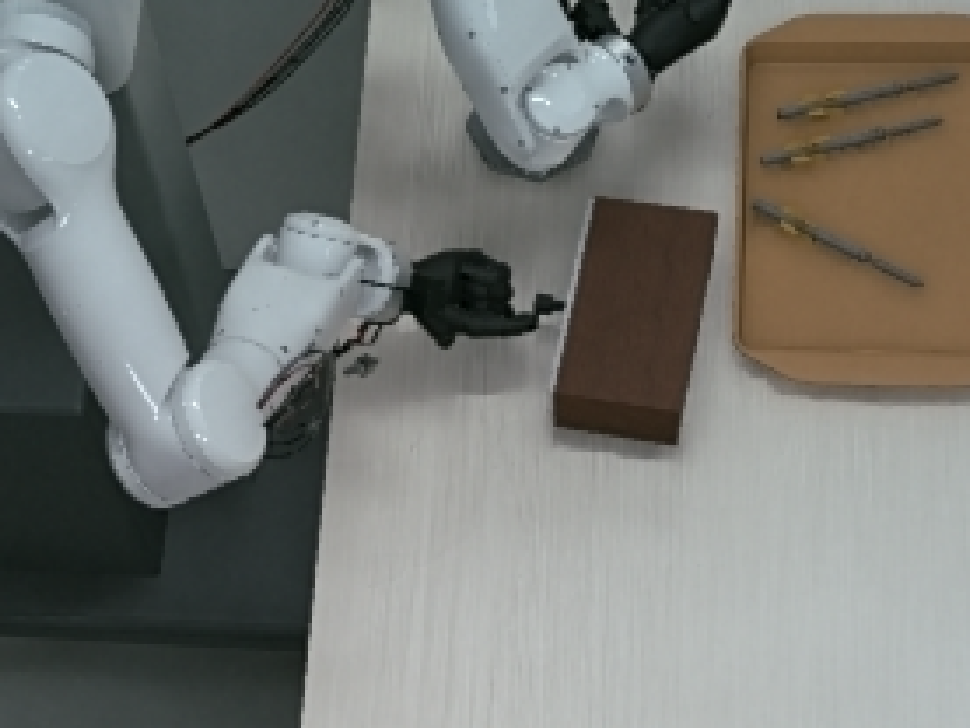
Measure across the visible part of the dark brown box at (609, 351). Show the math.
True size ≈ 23.7 cm
Endpoints: (594, 433), (638, 203)
Apparent size = √((638 − 594)² + (433 − 203)²) = 234 px
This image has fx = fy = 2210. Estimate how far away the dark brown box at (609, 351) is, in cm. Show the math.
Depth = focal length × true size ÷ apparent size = 2210 × 23.7 ÷ 234 = 223.8 cm
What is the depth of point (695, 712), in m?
2.116
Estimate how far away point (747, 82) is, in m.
2.331
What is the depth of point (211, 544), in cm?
291.6
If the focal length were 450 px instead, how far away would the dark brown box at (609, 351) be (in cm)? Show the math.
Depth = focal length × true size ÷ apparent size = 450 × 23.7 ÷ 234 = 45.6 cm
